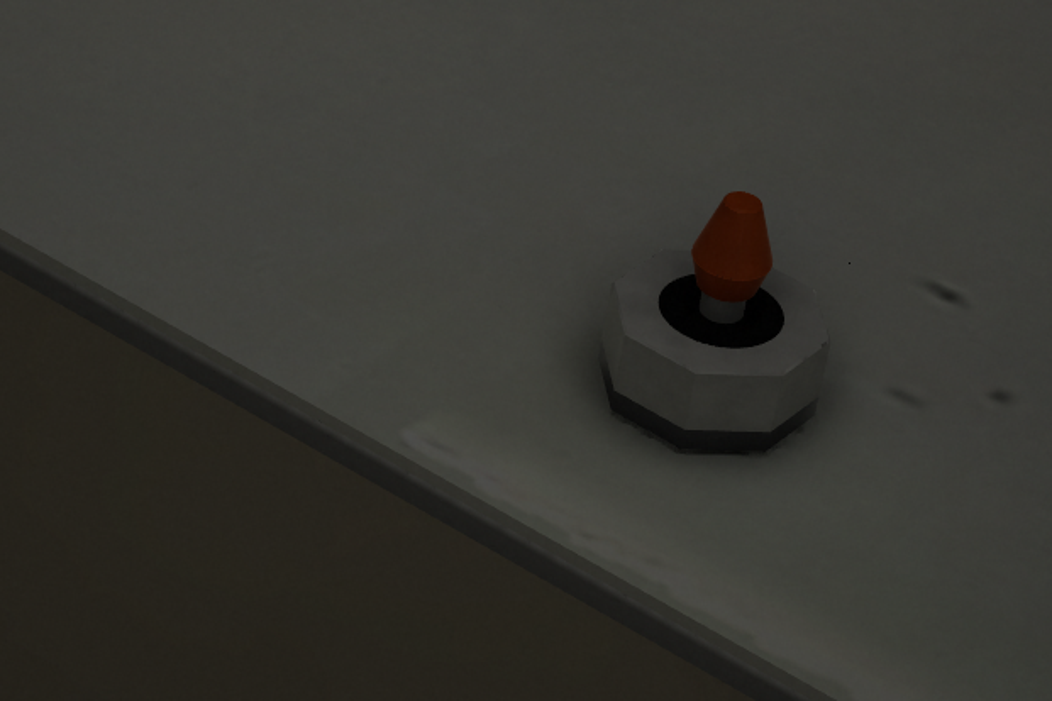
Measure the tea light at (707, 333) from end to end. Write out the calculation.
Physical size ~ 3.1 cm
Opposite edges: (650, 257), (784, 436)
Size in the image = sqrt((784 - 650)**2 + (436 - 257)**2) = 224 px
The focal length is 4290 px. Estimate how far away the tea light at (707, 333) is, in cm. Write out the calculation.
Depth = focal length * physical size / size in the image = 4290 * 3.1 / 224 = 59.4 cm
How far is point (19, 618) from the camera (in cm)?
52.8
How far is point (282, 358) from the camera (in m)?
0.573
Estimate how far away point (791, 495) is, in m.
0.563
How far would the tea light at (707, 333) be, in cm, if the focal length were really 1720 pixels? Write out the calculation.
Depth = focal length * physical size / size in the image = 1720 * 3.1 / 224 = 23.8 cm
